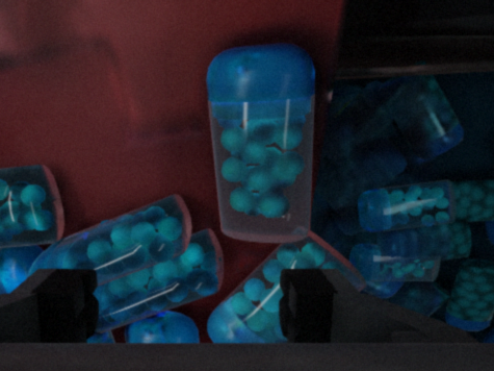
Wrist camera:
Operator: Quick check: width of the filled capped tube near (254,189)?
(A) 3.5 cm (B) 7.5 cm (C) 16.0 cm
Robot: (A) 3.5 cm
Operator: Estimate the camera's range to the filled capped tube near (254,189).
(A) 12.8 cm (B) 6.6 cm (C) 48.1 cm (D) 24.8 cm
Robot: (A) 12.8 cm
